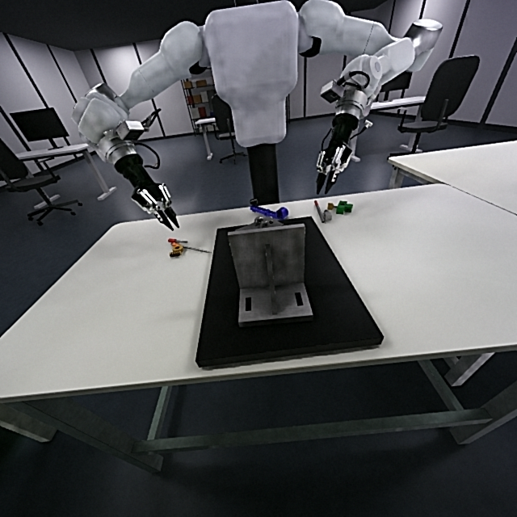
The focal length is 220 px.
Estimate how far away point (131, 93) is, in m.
0.761
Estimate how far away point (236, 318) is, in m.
0.372
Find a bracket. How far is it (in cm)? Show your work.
Pixel: (265, 276)
Edge pixels: (266, 227), (276, 323)
Apparent size = √((276 − 266)² + (323 − 227)²) = 97 px
Physical size ≈ 15.5 cm
Distance from the camera = focal length × physical size ÷ apparent size = 220 × 15.5 ÷ 97 = 35.2 cm
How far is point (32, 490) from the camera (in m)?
0.782
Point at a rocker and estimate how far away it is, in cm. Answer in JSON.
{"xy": [277, 214], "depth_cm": 67.2}
